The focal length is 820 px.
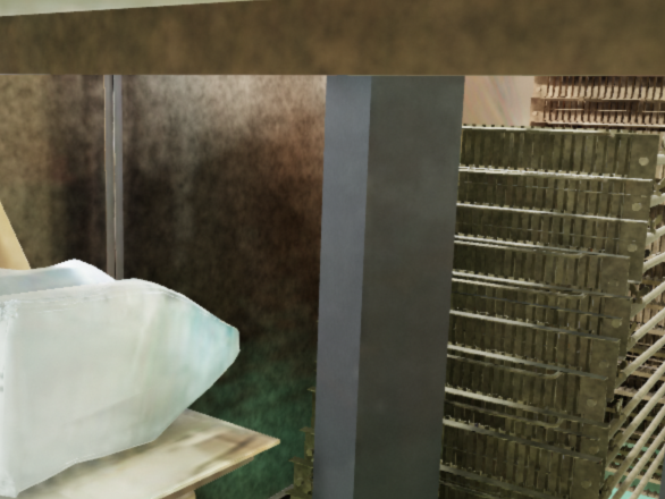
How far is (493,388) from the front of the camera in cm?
107.2

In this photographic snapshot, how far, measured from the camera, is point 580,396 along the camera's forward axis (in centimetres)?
100.7

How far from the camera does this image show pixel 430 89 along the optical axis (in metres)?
0.88

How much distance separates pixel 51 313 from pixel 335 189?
0.57 metres

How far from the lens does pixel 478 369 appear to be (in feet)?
3.55

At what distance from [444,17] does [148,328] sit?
230 mm

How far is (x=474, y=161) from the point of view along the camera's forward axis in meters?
1.15

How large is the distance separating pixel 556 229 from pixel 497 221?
3.17 inches

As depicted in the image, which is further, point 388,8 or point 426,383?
point 426,383

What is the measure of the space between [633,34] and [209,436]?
320 millimetres

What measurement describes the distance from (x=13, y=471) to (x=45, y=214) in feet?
1.82

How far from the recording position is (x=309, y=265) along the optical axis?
4.442 ft

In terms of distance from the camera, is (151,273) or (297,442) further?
(297,442)

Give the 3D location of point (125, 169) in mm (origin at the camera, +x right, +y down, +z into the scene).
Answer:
(-250, -96, 989)

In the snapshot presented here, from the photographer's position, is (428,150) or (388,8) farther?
(428,150)

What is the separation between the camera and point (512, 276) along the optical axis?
3.592ft

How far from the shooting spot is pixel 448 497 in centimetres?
108.8

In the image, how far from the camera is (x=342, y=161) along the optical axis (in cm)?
92.1

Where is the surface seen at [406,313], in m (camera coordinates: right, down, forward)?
(0.083, 0.072, 0.915)

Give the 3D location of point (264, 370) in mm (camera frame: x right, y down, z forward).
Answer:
(-106, 190, 1283)

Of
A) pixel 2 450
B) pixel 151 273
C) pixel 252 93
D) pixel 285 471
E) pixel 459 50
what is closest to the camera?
pixel 459 50

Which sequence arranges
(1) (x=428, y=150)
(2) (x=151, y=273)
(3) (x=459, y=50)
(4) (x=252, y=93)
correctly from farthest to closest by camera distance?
(4) (x=252, y=93) > (2) (x=151, y=273) > (1) (x=428, y=150) > (3) (x=459, y=50)

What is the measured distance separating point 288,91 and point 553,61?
964mm
